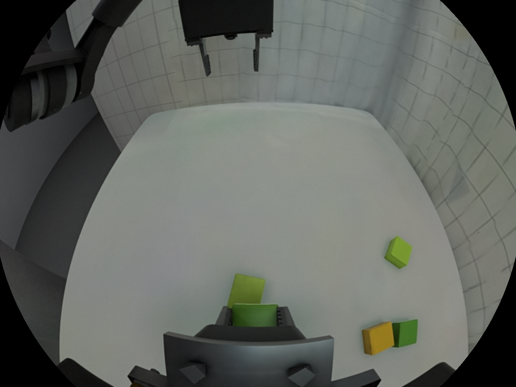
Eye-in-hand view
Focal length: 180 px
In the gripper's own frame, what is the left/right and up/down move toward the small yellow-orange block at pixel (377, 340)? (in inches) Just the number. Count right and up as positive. [4.5, -2.3]
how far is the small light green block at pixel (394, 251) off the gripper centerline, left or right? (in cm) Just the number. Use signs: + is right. 15.8
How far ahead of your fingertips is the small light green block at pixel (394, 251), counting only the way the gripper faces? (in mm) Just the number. 64
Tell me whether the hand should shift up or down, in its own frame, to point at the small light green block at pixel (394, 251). up
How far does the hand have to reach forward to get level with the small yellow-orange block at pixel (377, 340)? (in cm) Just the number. 1.2
